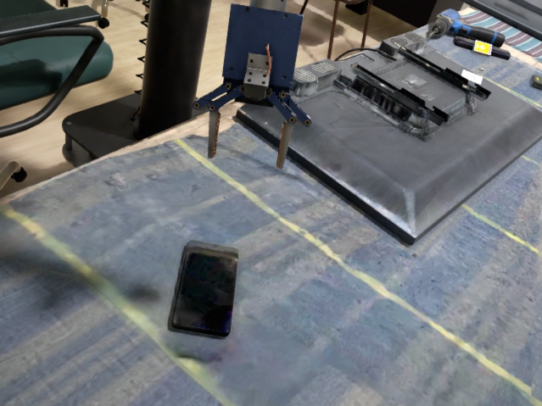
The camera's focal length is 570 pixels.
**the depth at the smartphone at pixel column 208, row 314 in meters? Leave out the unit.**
0.739

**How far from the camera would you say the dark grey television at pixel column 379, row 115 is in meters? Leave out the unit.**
1.165

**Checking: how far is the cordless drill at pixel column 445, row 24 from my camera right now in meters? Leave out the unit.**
1.701

